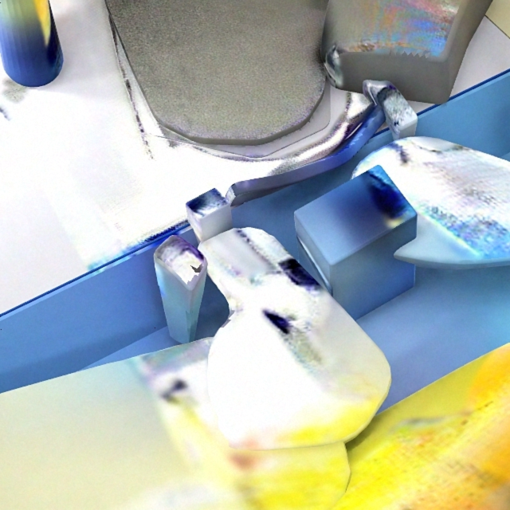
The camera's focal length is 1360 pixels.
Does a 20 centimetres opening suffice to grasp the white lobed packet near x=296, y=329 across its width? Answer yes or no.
Yes.
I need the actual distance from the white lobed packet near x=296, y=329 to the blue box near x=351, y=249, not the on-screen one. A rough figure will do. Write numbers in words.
Nine centimetres.
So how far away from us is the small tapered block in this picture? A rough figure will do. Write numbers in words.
One hundred twenty-one centimetres.
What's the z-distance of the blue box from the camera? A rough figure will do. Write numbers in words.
One hundred twenty-two centimetres.
